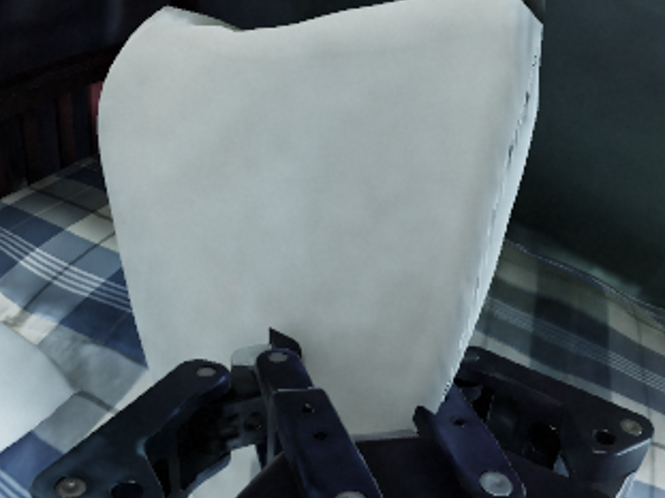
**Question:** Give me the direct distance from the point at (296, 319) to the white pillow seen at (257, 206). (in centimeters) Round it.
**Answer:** 3 cm

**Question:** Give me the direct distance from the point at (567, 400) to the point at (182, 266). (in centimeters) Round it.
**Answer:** 13 cm

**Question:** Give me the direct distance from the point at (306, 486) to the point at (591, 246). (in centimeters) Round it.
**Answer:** 131 cm

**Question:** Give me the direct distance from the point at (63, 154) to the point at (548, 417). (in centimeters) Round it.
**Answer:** 110 cm

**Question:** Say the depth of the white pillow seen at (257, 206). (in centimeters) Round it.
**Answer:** 14 cm

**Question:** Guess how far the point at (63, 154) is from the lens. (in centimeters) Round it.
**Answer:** 97 cm

